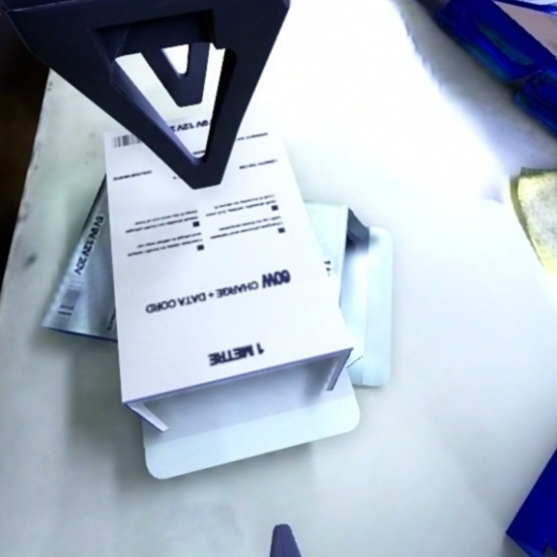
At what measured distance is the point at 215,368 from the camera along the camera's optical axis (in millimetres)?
121

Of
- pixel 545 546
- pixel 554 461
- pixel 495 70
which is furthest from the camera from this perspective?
pixel 495 70

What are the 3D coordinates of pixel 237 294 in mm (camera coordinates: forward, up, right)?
(134, -8, -20)

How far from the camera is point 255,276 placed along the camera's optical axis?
13.8 centimetres

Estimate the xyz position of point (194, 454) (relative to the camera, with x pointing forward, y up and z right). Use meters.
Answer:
(0.123, -0.077, -0.037)

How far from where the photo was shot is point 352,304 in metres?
0.176

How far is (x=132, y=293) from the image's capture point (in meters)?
0.131

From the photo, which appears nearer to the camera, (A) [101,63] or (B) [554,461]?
(A) [101,63]

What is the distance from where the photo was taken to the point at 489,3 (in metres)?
0.270

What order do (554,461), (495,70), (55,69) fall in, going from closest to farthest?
(55,69) → (554,461) → (495,70)

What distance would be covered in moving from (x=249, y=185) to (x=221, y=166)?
0.097 ft

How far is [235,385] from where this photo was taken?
13.7 cm

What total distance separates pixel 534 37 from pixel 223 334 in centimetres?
32.9

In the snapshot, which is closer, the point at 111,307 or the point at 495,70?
the point at 111,307

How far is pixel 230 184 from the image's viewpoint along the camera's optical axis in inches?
6.18

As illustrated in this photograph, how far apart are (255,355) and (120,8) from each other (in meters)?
0.114

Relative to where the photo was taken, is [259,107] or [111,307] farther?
[259,107]

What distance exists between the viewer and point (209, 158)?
0.123 meters

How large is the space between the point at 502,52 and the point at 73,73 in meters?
0.311

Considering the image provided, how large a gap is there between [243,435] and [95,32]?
0.476 ft

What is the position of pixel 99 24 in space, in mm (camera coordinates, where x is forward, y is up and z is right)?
(67, 59, -42)

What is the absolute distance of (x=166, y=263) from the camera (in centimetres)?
13.7

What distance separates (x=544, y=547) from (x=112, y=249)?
0.738 ft
